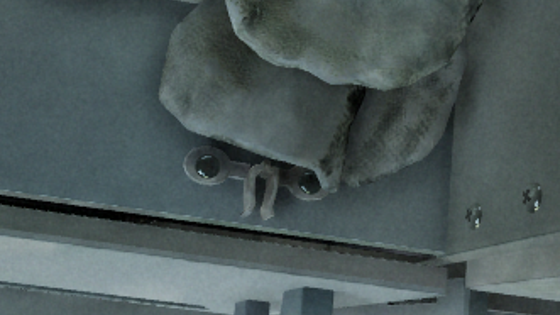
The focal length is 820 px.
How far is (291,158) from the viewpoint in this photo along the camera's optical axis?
8.99 inches

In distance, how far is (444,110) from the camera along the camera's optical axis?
9.73 inches

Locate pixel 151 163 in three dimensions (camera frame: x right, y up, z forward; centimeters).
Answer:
(-3.7, -0.2, 23.9)

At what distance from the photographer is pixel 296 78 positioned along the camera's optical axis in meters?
0.24

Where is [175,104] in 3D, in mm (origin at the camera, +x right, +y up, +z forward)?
(-30, 15, 235)

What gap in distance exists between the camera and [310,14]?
0.24 metres

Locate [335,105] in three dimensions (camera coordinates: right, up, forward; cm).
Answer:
(1.6, 1.5, 24.2)

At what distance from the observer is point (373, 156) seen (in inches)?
9.69

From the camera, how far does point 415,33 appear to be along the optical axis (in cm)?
22.9

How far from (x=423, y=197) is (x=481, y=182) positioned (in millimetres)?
23

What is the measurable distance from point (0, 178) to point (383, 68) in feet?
0.36

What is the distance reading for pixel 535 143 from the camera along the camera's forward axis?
0.21 m

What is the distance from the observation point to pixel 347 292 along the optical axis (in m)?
0.28

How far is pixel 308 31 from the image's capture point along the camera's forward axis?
23.3 centimetres
